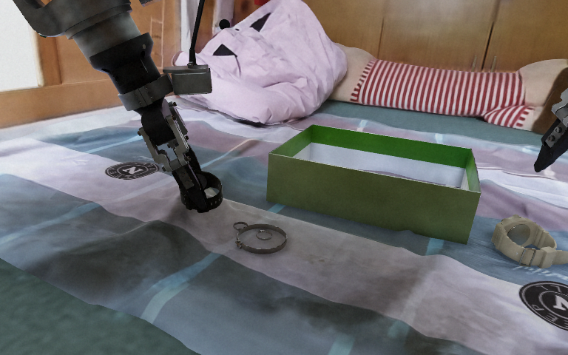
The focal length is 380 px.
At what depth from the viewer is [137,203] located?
0.510m

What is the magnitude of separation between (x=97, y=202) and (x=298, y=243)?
27.6cm

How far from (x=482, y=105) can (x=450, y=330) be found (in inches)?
40.84

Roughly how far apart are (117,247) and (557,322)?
432 millimetres

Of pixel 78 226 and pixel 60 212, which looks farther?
pixel 60 212

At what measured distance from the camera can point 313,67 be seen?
3.684 feet

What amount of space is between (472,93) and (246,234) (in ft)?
3.342

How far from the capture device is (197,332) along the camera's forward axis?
31.4cm

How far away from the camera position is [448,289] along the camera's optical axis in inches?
14.57

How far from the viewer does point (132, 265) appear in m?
0.372

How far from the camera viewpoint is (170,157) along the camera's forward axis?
2.300 feet

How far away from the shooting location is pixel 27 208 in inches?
19.04

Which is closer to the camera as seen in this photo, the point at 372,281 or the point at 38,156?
the point at 372,281

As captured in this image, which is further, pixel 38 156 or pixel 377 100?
pixel 377 100

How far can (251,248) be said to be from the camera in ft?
1.383

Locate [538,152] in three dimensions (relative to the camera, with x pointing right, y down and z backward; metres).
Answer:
(0.571, -0.056, -0.850)

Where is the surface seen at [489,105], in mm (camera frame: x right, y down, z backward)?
(634, -222, -1165)
